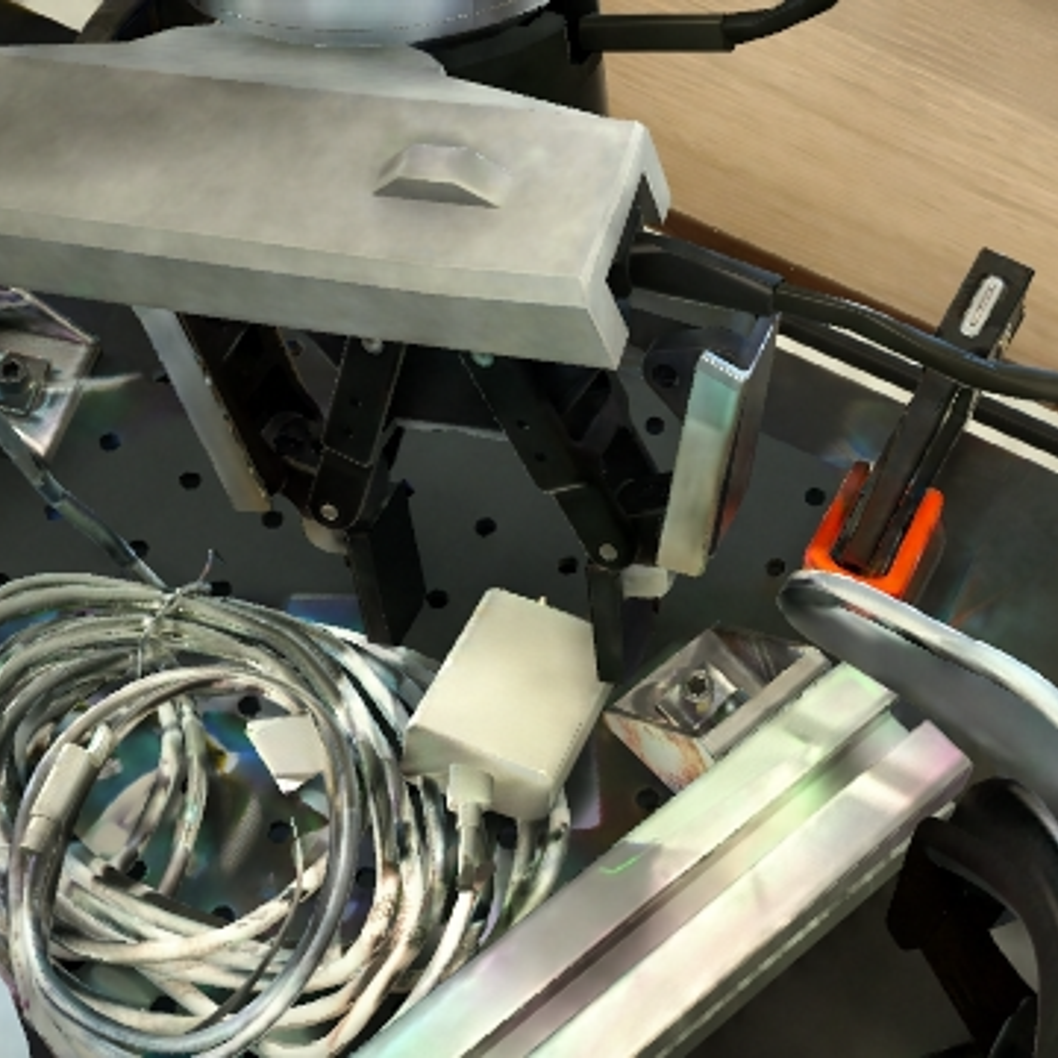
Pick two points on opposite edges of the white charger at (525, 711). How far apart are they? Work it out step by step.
Actual size ≈ 3.9 cm
Edge pixels: (440, 669), (584, 741)
Size in pixels = √((584 - 440)² + (741 - 669)²) = 161 px
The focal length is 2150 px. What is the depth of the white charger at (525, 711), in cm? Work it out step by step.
Distance from the camera = focal length × actual size / size in pixels = 2150 × 3.9 / 161 = 52.1 cm
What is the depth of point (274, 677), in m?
0.52
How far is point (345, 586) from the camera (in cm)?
56.5
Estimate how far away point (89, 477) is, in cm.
57.6
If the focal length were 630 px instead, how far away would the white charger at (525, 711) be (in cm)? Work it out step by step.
Distance from the camera = focal length × actual size / size in pixels = 630 × 3.9 / 161 = 15.3 cm
